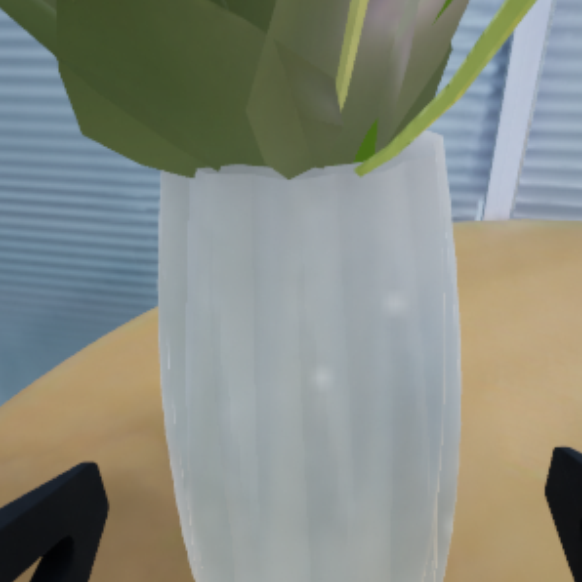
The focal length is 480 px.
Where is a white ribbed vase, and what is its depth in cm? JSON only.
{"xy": [301, 418], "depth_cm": 7.8}
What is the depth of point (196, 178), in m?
0.068
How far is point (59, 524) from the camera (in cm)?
8.9
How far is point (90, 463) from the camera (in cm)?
10.1
